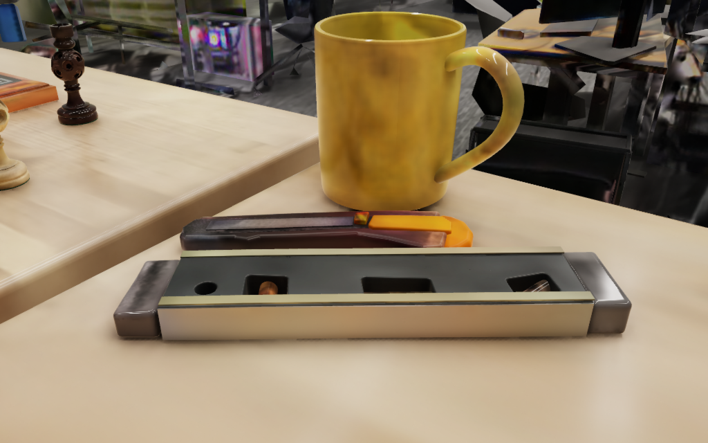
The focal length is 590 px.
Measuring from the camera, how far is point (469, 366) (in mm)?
235

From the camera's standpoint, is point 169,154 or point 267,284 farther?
point 169,154

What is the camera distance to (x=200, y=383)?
0.225 m

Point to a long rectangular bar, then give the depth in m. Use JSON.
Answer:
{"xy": [199, 287], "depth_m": 0.254}

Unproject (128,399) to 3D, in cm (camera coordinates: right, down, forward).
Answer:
(-8.3, 6.5, 21.8)

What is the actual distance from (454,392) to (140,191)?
9.73 inches

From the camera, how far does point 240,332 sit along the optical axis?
24.5 cm

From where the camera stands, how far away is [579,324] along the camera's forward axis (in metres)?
0.248

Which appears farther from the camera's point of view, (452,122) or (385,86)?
(452,122)

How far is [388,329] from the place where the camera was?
0.809 ft

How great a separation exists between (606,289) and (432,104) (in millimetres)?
132

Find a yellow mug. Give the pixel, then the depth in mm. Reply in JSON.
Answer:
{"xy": [413, 64], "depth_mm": 306}

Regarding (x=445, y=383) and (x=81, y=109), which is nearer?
(x=445, y=383)

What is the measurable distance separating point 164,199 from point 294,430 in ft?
0.682

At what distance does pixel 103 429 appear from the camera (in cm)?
20.5

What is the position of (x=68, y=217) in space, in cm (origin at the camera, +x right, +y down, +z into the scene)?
(-16.7, -0.3, 34.6)

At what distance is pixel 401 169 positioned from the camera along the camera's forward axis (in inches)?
13.16

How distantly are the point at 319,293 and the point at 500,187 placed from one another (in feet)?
0.604

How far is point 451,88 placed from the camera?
32.8 cm
